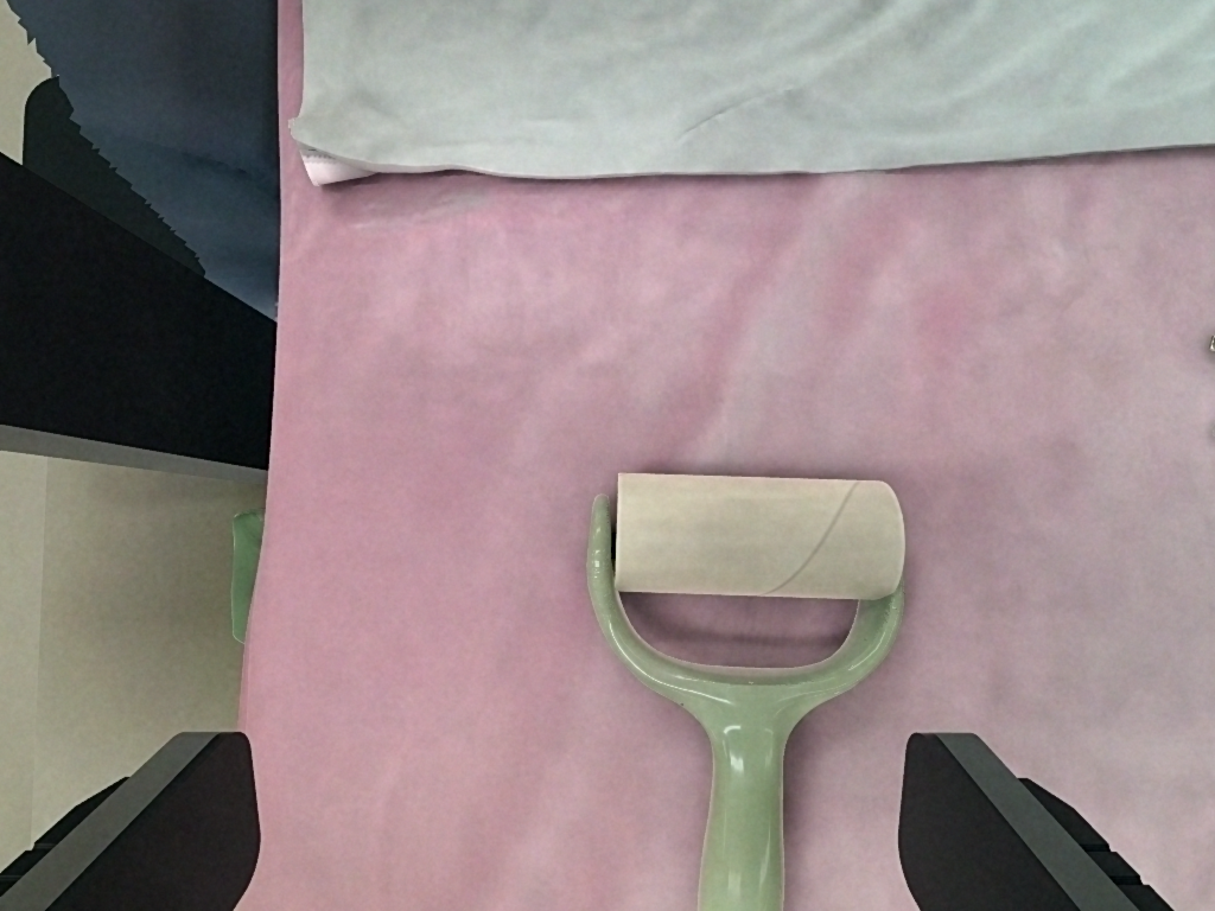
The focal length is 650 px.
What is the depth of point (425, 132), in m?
0.28
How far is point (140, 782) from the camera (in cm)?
7.1
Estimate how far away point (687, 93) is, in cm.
28.2
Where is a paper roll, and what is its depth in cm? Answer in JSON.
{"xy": [803, 535], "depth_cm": 22.2}
